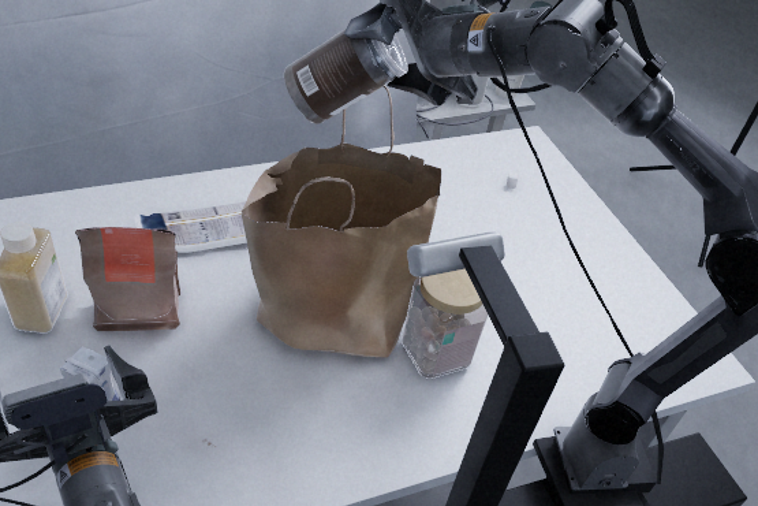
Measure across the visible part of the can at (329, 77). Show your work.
Actual size ≈ 13.3 cm
Edges: (292, 100), (397, 38)
Size in pixels = √((397 - 292)² + (100 - 38)²) = 122 px
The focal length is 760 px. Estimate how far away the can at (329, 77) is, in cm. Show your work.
Distance from the camera = focal length × actual size / size in pixels = 760 × 13.3 / 122 = 82.9 cm
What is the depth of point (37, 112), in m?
1.516
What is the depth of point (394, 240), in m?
0.975
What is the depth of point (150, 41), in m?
1.504
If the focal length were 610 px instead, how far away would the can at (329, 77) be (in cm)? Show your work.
Distance from the camera = focal length × actual size / size in pixels = 610 × 13.3 / 122 = 66.5 cm
